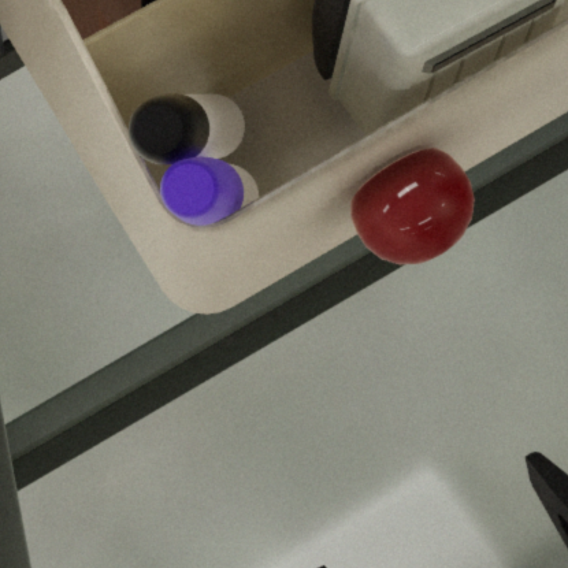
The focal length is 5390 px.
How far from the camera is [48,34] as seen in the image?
1.317 m

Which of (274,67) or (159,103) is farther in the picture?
(274,67)

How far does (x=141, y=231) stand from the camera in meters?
1.348

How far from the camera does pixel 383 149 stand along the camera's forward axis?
1313 mm

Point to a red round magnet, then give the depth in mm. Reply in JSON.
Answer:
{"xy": [430, 216], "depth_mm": 1318}

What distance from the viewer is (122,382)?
1861 mm

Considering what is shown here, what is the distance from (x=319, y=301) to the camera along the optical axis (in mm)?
1885

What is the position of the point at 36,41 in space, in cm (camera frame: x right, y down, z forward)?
(-6.2, -6.0, 134.4)

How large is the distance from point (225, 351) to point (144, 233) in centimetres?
53.3

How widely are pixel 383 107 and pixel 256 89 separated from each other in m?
0.065

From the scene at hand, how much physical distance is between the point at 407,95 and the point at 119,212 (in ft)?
0.305

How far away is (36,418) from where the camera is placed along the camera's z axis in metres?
1.858

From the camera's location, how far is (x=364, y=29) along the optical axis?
1.289 metres

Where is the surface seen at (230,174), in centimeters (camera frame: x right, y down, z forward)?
(-1.3, -2.6, 129.5)

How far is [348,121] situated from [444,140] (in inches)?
2.06

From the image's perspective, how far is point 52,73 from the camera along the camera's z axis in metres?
1.347
